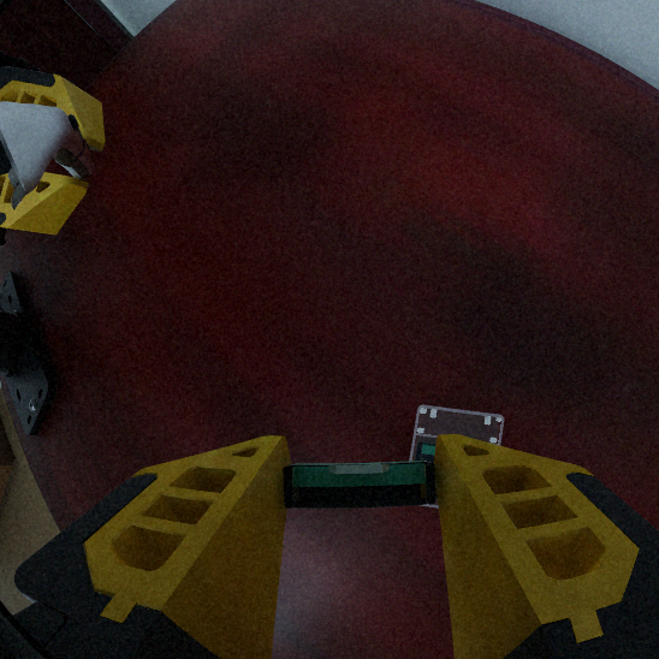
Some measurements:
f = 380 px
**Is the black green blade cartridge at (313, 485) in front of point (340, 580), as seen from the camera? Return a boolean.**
true

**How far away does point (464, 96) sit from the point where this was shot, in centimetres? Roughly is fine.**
22 centimetres

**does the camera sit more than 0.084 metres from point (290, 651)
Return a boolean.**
true

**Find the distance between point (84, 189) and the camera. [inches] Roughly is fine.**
5 inches

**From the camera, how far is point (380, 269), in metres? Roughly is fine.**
0.21 metres

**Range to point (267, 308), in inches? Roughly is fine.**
9 inches

